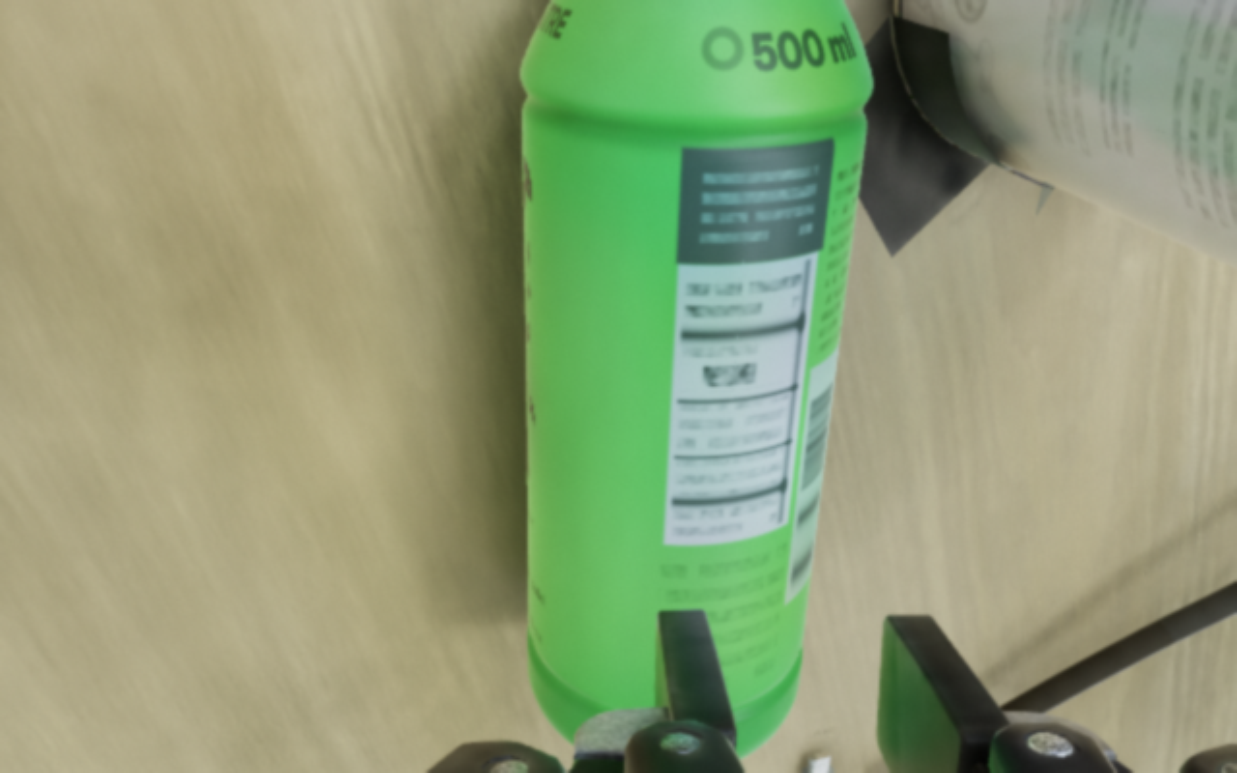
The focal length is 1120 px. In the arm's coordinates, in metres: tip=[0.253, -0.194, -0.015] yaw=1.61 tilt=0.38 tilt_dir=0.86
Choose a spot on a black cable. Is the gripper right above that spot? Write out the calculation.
Black cable: at (1079, 683)
Where the gripper would land: (670, 484)
Gap right in the image ~ 0.157 m
Gap up in the image ~ -0.125 m
Image right, in the arm's axes = (cos(yaw), sin(yaw)) = (cos(1.61), sin(1.61)) = (-0.039, 0.999)
Image up, in the arm's axes = (-sin(yaw), cos(yaw)) = (-0.999, -0.039)
Move = gap right * image right + gap up * image up = 0.157 * (-0.039, 0.999) + (-0.125) * (-0.999, -0.039) = (0.119, 0.162) m
Goal = tip + move = (0.253, -0.194) + (0.119, 0.162) = (0.372, -0.032) m
Length of the move = sqrt(0.119**2 + 0.162**2) = 0.201 m
Lined up (within 0.02 m)? 0.201 >= 0.02, so no
